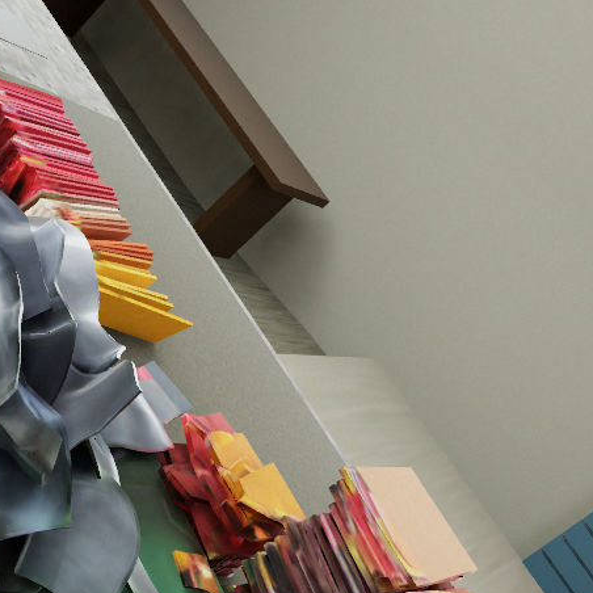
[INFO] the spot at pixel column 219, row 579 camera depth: 61.7cm
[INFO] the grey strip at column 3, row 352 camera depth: 44.2cm
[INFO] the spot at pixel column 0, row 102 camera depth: 76.0cm
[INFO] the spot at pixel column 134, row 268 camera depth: 74.6cm
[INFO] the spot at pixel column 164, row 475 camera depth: 56.3cm
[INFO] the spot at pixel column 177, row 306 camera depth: 84.4cm
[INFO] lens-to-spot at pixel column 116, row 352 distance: 46.0cm
